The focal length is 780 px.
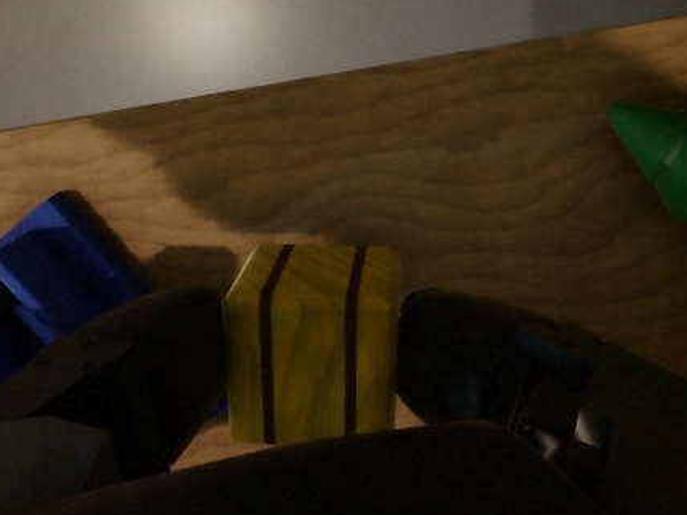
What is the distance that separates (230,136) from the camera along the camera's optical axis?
18.0cm

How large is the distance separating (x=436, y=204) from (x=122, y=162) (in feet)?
0.244

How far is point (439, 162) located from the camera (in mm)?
177

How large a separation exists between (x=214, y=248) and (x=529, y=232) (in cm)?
7.5

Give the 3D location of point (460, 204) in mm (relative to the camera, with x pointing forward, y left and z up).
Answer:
(179, -27, 12)

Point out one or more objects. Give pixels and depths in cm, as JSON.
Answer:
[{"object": "yellow block", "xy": [342, 329], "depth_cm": 12.7}]

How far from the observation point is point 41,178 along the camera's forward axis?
18.9cm

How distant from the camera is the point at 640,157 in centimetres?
15.9

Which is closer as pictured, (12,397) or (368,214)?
(12,397)

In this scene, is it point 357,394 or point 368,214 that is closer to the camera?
point 357,394

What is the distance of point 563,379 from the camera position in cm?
10.1

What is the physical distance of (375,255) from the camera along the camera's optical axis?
14.6 centimetres

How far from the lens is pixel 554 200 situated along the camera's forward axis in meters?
0.177

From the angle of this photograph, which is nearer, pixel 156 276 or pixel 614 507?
pixel 614 507

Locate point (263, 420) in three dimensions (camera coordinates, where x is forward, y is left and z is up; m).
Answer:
(0.134, 0.014, -0.028)

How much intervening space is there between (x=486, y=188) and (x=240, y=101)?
5.9 centimetres

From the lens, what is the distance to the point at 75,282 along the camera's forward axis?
0.608 feet

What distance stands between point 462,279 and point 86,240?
89 mm
